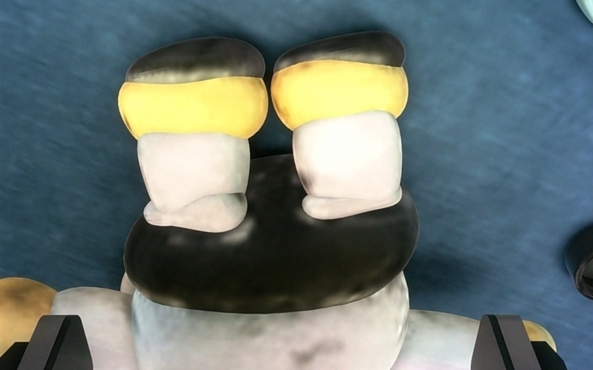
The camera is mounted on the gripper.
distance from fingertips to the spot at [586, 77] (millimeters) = 115
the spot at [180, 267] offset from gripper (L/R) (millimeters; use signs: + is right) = -26
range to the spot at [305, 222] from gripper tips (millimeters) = 27
